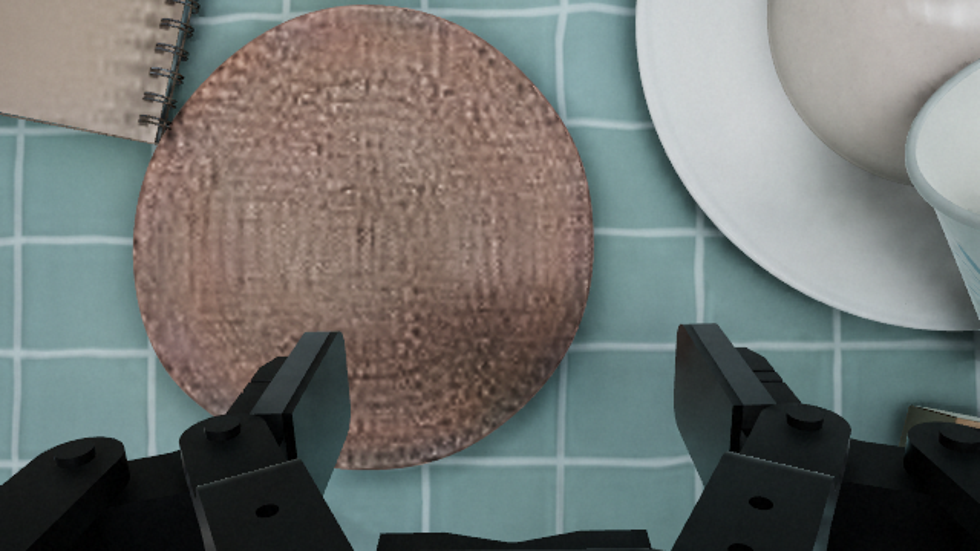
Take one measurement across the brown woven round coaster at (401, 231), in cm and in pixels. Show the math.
Real span ≈ 15.6 cm
Edge pixels: (158, 143), (578, 324)
Apparent span = sqrt((578 - 158)^2 + (324 - 143)^2) = 457 px
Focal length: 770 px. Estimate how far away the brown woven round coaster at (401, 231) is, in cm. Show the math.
Depth = focal length * real span / apparent span = 770 * 15.6 / 457 = 26.3 cm
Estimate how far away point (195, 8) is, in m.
0.263
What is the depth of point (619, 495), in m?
0.262
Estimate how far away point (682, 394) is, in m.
0.149
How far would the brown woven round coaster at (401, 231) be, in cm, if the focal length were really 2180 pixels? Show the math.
Depth = focal length * real span / apparent span = 2180 * 15.6 / 457 = 74.4 cm
